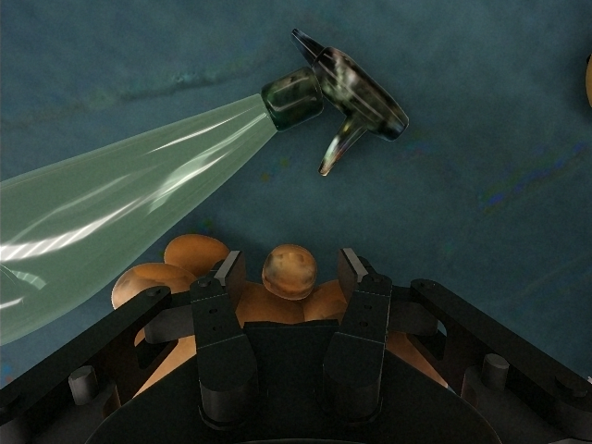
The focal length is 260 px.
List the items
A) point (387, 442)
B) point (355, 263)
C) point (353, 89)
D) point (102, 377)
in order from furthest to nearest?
point (353, 89) → point (355, 263) → point (102, 377) → point (387, 442)

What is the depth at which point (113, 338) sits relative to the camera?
0.076 meters

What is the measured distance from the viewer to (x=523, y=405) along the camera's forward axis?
61mm

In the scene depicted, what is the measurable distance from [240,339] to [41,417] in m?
0.046

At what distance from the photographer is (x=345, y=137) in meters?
0.162

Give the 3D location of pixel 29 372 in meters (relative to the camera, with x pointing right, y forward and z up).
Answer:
(-0.067, 0.064, -0.038)

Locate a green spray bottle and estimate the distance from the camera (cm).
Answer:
(121, 203), 13.5 cm

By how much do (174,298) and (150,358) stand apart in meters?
0.022

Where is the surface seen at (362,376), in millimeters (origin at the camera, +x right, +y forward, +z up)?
(13, 52, -31)

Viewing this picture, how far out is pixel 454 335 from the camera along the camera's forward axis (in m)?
0.082

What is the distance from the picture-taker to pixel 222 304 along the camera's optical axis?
3.28 inches

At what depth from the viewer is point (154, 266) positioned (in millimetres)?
138

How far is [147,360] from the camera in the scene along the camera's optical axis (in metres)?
0.093

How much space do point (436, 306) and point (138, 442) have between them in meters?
0.089

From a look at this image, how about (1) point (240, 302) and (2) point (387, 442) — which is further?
(1) point (240, 302)

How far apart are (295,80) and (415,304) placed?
13.2cm

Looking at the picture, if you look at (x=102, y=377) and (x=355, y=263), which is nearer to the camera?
(x=102, y=377)

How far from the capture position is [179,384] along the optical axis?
0.061m
